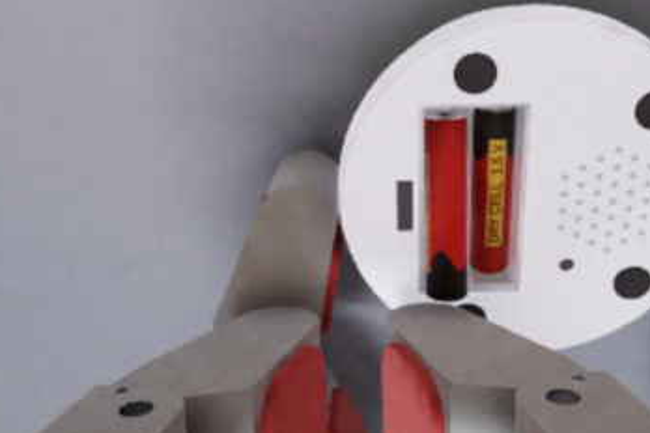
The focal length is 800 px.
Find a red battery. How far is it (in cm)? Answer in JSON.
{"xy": [452, 208], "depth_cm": 18.2}
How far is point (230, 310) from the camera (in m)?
0.20
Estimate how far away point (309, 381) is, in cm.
16.8
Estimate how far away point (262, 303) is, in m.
0.19
